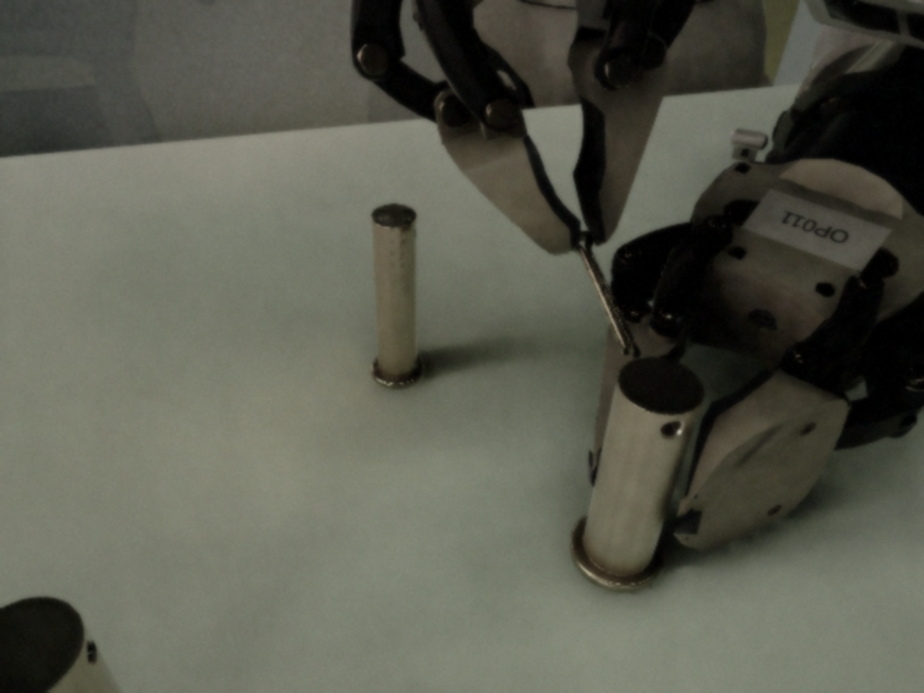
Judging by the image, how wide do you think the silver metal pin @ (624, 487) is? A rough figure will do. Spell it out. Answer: two centimetres
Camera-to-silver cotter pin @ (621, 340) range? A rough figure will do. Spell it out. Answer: nineteen centimetres
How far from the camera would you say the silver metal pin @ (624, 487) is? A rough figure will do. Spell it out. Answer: eighteen centimetres
